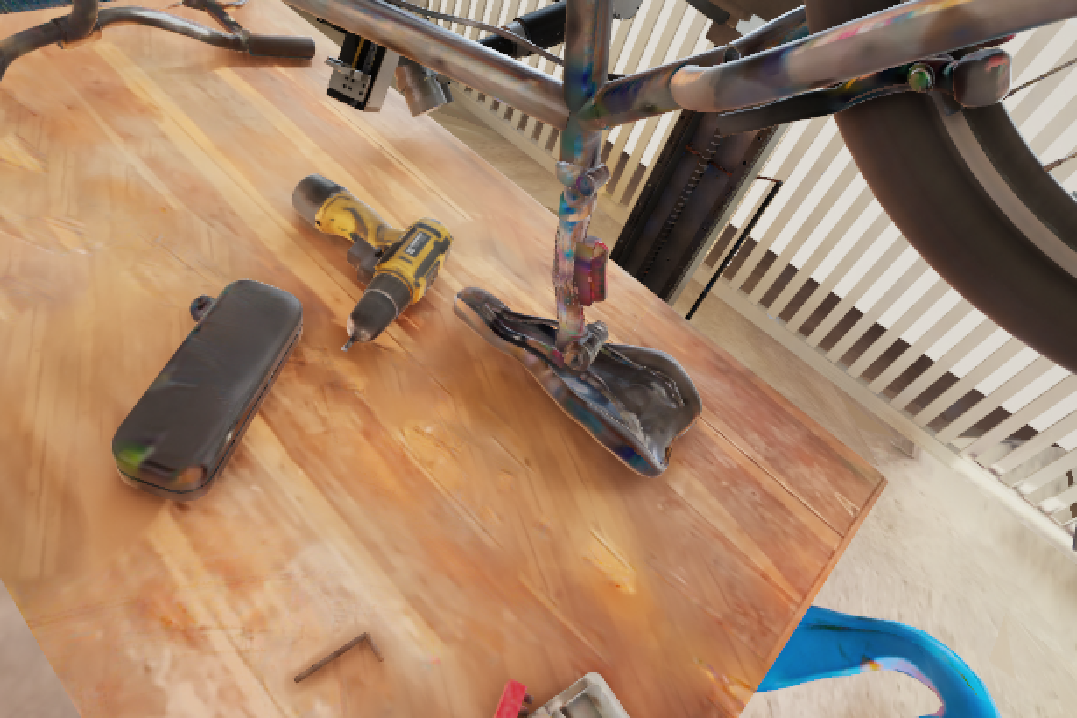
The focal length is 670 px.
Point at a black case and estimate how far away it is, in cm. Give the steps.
Pixel: (240, 338)
Endpoints: (166, 363), (255, 415)
Apparent size = √((255 − 166)² + (415 − 363)²) = 103 px
Physical size ≈ 8.5 cm
Distance = focal length × physical size / apparent size = 670 × 8.5 / 103 = 55.3 cm
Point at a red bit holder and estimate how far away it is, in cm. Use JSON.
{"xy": [512, 703], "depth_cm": 45.8}
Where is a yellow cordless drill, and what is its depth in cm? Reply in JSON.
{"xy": [391, 267], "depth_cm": 68.8}
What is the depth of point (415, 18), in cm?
53.4
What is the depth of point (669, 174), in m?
1.095
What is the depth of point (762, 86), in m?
0.359
